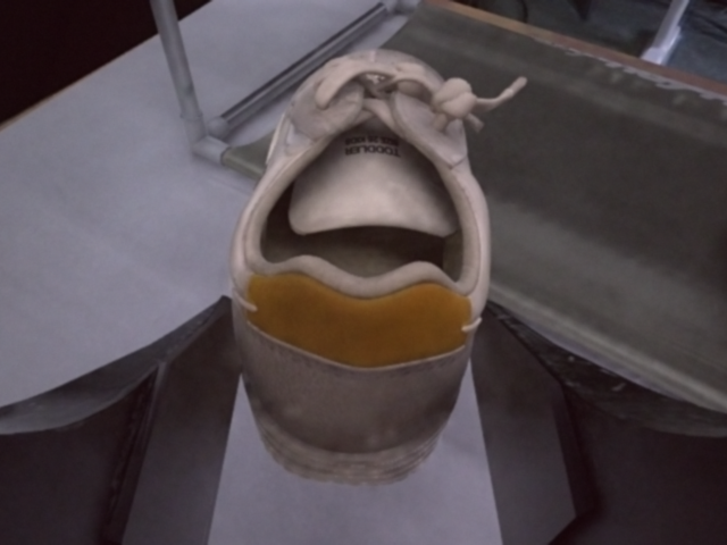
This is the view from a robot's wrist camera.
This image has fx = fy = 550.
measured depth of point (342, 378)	10.7 centimeters
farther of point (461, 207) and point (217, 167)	point (217, 167)
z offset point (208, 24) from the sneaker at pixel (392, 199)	35.0 centimeters
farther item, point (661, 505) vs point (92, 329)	point (92, 329)
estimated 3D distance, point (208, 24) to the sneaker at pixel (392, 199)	43.0 centimeters
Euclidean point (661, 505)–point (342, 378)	6.0 centimeters
